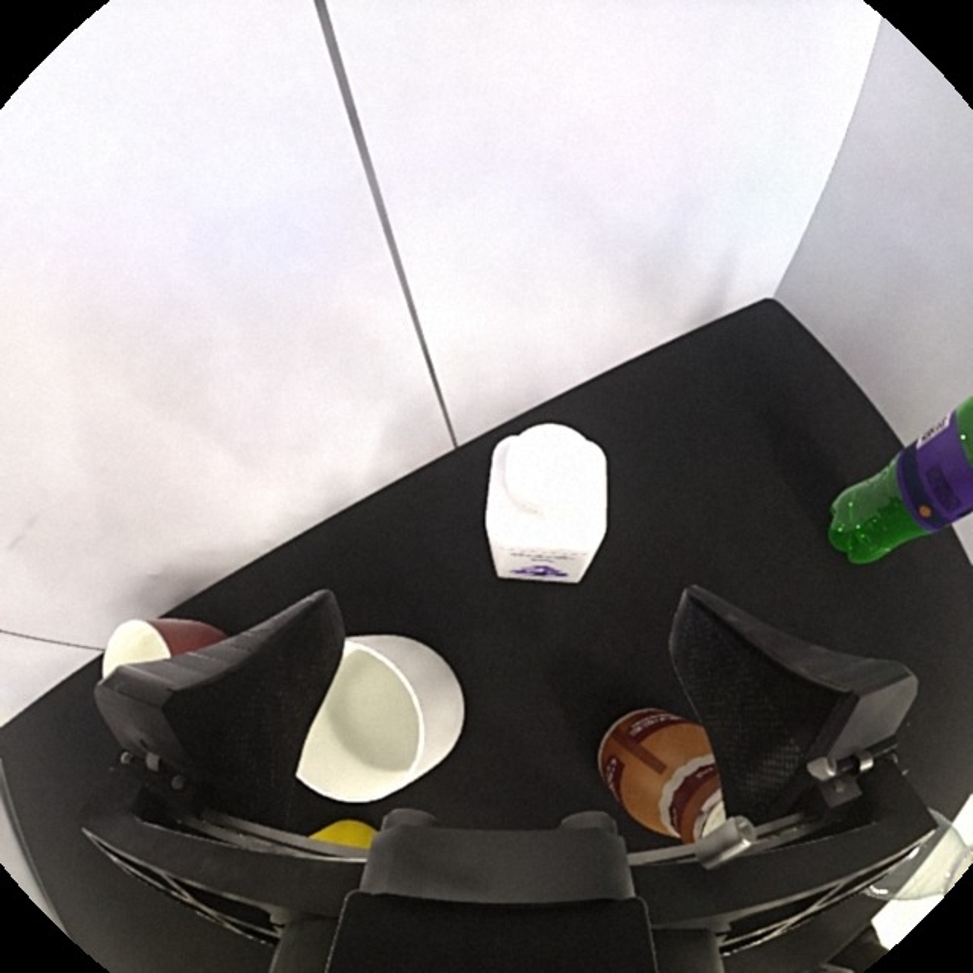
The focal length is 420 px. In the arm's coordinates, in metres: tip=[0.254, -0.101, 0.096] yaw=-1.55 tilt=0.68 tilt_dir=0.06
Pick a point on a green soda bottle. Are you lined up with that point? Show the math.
Green soda bottle: at (900, 494)
Where the gripper would land, going straight down: (517, 641)
Offset right in the image ≈ 0.251 m
Offset up in the image ≈ 0.058 m
Image right, in the arm's axes = (cos(yaw), sin(yaw)) = (cos(-1.55), sin(-1.55)) = (0.021, -1.000)
Image up, in the arm's axes = (-sin(yaw), cos(yaw)) = (1.000, 0.021)
Move = offset right × image right + offset up × image up = 0.251 × (0.021, -1.000) + 0.058 × (1.000, 0.021) = (0.063, -0.250) m
Goal = tip + move = (0.254, -0.101) + (0.063, -0.250) = (0.317, -0.351) m
Distance to move = √(0.063² + (-0.250)²) = 0.258 m
Lined up (within 0.02 m)? 0.258 ≥ 0.02, so no
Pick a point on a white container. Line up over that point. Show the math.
White container: at (563, 494)
Where the gripper would land, going straight down: (517, 641)
Offset right in the image ≈ 0.020 m
Offset up in the image ≈ 0.053 m
Image right, in the arm's axes = (cos(yaw), sin(yaw)) = (cos(-1.55), sin(-1.55)) = (0.021, -1.000)
Image up, in the arm's axes = (-sin(yaw), cos(yaw)) = (1.000, 0.021)
Move = offset right × image right + offset up × image up = 0.020 × (0.021, -1.000) + 0.053 × (1.000, 0.021) = (0.053, -0.019) m
Goal = tip + move = (0.254, -0.101) + (0.053, -0.019) = (0.307, -0.120) m
Distance to move = √(0.053² + (-0.019)²) = 0.056 m
Lined up already (within 0.02 m)? 0.056 ≥ 0.02, so no
